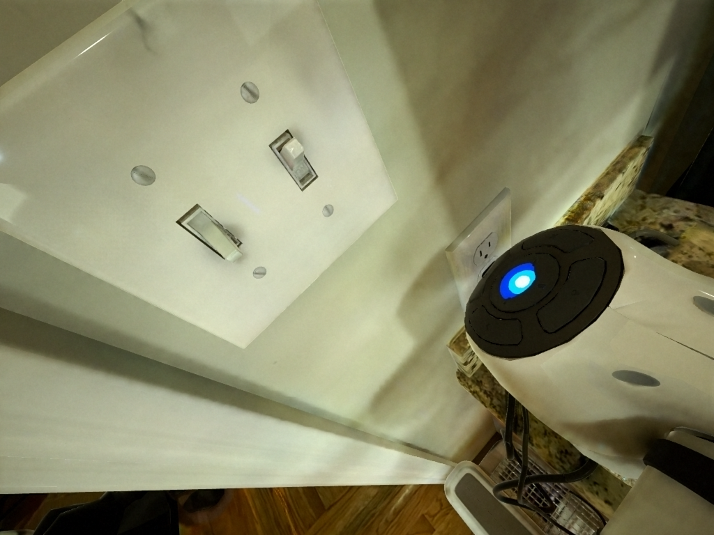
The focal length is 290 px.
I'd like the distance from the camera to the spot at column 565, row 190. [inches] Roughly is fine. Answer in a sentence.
The spot at column 565, row 190 has a depth from the camera of 14 inches.

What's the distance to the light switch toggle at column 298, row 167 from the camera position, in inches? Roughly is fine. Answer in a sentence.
The range from the camera to the light switch toggle at column 298, row 167 is 5 inches.

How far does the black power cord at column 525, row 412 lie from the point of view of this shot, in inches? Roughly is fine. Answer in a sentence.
From the viewpoint of this photo, the black power cord at column 525, row 412 is 13 inches away.

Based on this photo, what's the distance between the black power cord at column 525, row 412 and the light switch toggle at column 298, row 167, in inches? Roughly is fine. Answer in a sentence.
The segment joining the black power cord at column 525, row 412 and the light switch toggle at column 298, row 167 has a length of 14 inches.

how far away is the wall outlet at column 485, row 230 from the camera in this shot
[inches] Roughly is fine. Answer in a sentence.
The camera depth at the wall outlet at column 485, row 230 is 10 inches.

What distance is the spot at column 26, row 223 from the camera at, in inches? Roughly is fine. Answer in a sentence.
The distance from the camera to the spot at column 26, row 223 is 3 inches.

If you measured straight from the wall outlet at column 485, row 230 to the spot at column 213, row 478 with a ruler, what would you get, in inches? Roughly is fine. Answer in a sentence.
The wall outlet at column 485, row 230 and the spot at column 213, row 478 sit about 11 inches from each other.

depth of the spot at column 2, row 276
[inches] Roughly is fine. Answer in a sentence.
The distance between the camera and the spot at column 2, row 276 comes out to 4 inches.

